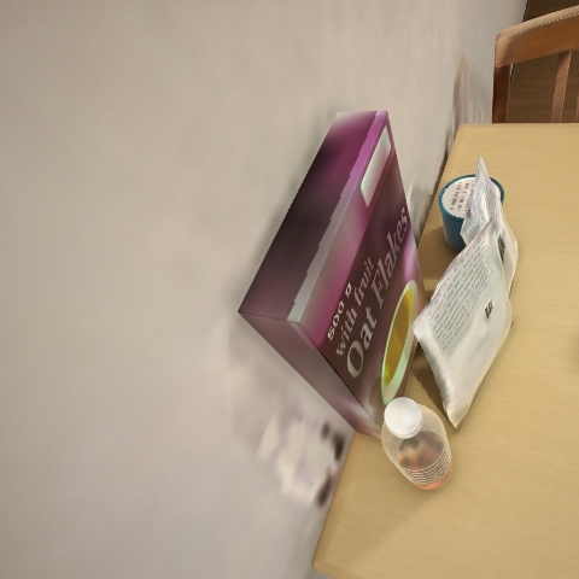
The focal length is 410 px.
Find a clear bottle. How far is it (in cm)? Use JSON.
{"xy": [421, 455], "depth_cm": 34.3}
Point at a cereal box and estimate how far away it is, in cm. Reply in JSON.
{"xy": [339, 221], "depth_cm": 28.1}
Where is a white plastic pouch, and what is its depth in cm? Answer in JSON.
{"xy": [467, 320], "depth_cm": 41.1}
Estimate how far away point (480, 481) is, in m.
0.450
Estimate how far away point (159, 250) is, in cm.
21.2
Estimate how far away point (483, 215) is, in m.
0.473
